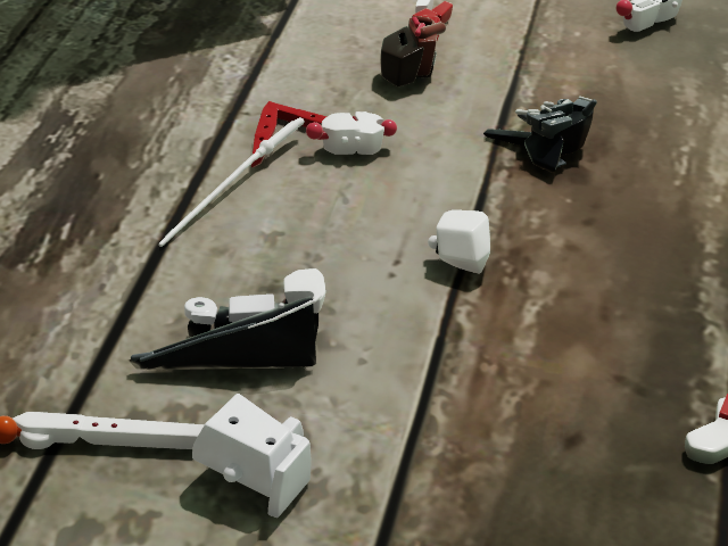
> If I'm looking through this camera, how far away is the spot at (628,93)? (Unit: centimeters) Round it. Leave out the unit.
66
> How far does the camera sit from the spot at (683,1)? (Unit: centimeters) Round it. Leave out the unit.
72
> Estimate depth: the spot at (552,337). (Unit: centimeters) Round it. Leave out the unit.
53
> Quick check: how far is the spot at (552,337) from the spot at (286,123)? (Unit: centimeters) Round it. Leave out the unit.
15
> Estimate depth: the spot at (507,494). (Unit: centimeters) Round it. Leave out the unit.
48
